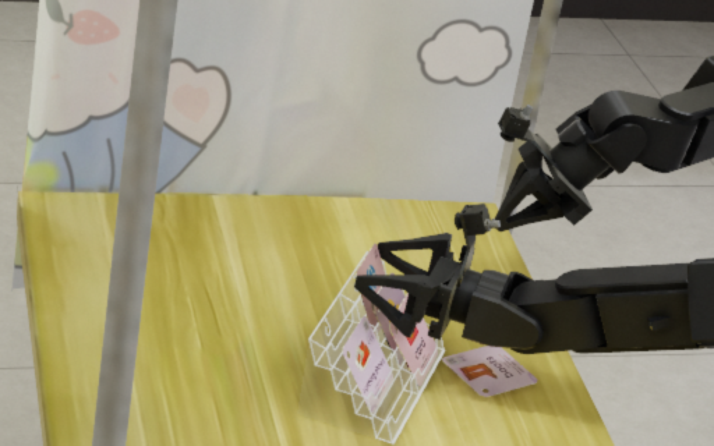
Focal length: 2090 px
Operator: How far away from the viewer does the pink ball flash card at pixel [375, 268] sit in cm? Number only.
Robot: 223
Operator: Say the depth of the surface at [375, 379]. Answer in cm. Number only.
Robot: 216
Operator: Quick sanity check: the surface at [264, 308] more than 110 centimeters out from the camera? Yes or no?
Robot: yes
Operator: Can you estimate how far the surface at [562, 255] is from the pink ball flash card at pixel [375, 268] in cm? Number only.
Robot: 181
Operator: depth from camera for the surface at [646, 379]
Answer in cm. Number only.
Robot: 367
Operator: How far off is the surface at [39, 220] from whoever took this picture in cm? Number only.
Robot: 240
